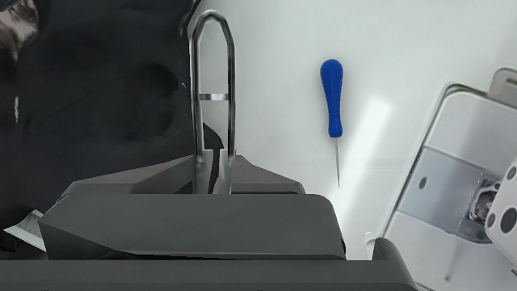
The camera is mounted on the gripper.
left shift needed to align gripper with the blue handled awl? Reply YES or NO. Answer: NO
Question for the scene: gripper goes 4 inches ahead in its facing direction — is the blue handled awl still beyond it? Reply YES or NO. Answer: YES
